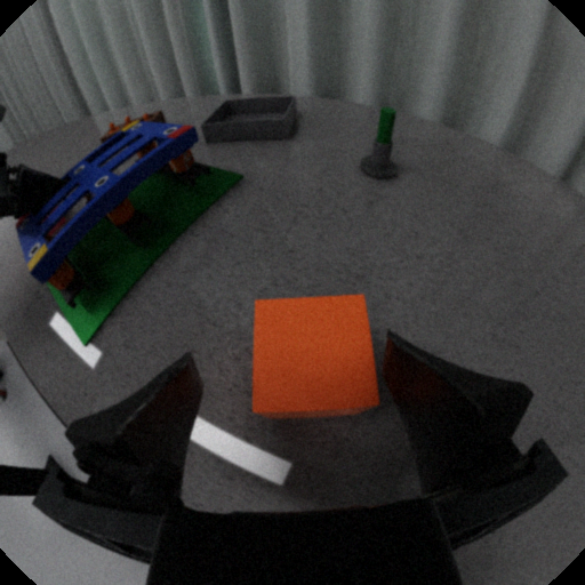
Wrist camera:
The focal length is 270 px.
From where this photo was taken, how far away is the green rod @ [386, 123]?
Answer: 22.9 centimetres.
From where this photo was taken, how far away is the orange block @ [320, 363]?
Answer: 12.2 centimetres.
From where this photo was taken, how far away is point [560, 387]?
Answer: 14.5 centimetres.
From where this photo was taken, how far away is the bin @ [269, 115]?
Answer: 37.7 centimetres.
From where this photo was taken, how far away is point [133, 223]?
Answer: 22.1 centimetres.
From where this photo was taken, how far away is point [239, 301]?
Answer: 21.1 centimetres.
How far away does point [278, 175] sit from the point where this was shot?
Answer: 29.1 centimetres.
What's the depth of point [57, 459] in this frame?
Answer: 21.5 centimetres.
